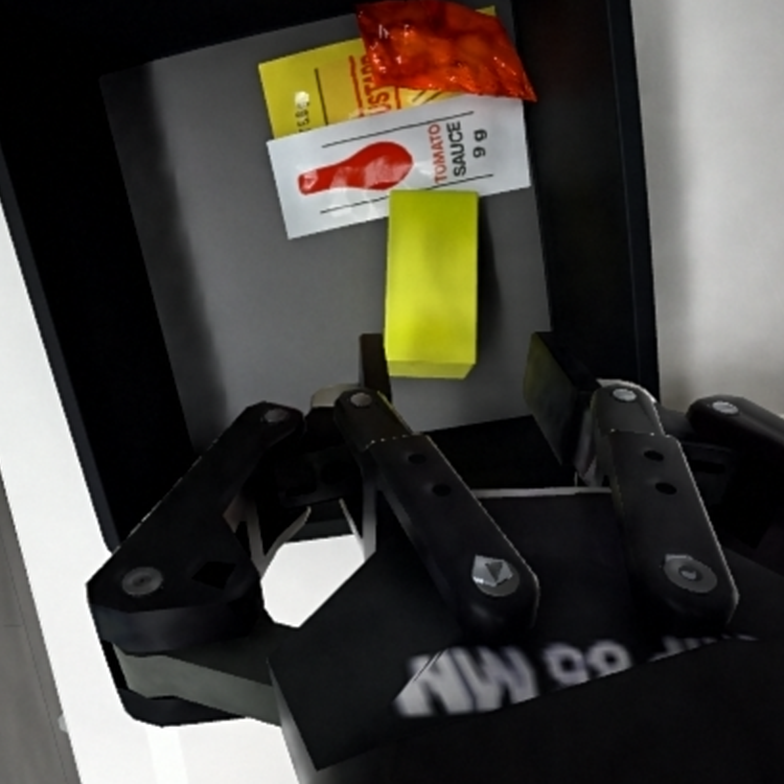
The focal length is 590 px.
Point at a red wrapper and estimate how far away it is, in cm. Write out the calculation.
Pixel: (430, 60)
Edge pixels: (362, 37), (515, 52)
Apparent span = √((515 − 362)² + (52 − 37)²) = 154 px
Physical span ≈ 4.9 cm
Depth = focal length × physical span / apparent span = 590 × 4.9 / 154 = 18.8 cm
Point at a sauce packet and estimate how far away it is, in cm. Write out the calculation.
Pixel: (355, 171)
Edge pixels: (278, 188), (525, 134)
Apparent span = √((525 − 278)² + (188 − 134)²) = 253 px
Physical span ≈ 8.4 cm
Depth = focal length × physical span / apparent span = 590 × 8.4 / 253 = 19.6 cm
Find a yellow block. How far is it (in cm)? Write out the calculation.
Pixel: (413, 315)
Edge pixels: (430, 377), (433, 190)
Apparent span = √((433 − 430)² + (377 − 190)²) = 187 px
Physical span ≈ 6.3 cm
Depth = focal length × physical span / apparent span = 590 × 6.3 / 187 = 19.9 cm
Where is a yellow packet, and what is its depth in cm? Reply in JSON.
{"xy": [322, 81], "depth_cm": 19.3}
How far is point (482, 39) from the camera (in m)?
0.18
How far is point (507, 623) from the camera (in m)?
0.07
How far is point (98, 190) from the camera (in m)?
0.20
